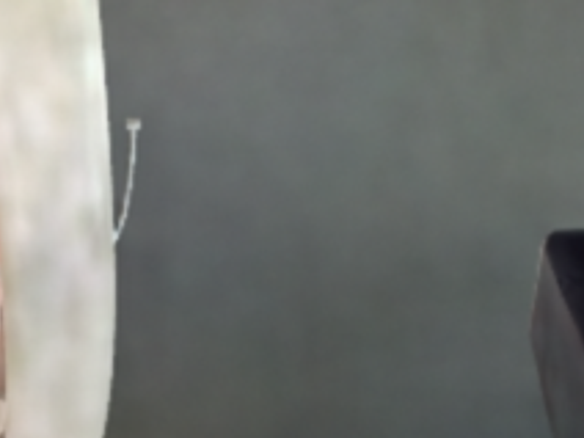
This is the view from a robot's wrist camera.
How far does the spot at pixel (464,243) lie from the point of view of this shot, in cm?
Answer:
Around 32 centimeters
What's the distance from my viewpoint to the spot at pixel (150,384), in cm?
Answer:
Around 34 centimeters
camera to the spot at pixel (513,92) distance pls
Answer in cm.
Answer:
Around 31 centimeters
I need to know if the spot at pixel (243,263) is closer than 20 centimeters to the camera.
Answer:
No
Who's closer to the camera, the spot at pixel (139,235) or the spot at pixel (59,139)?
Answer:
The spot at pixel (59,139)
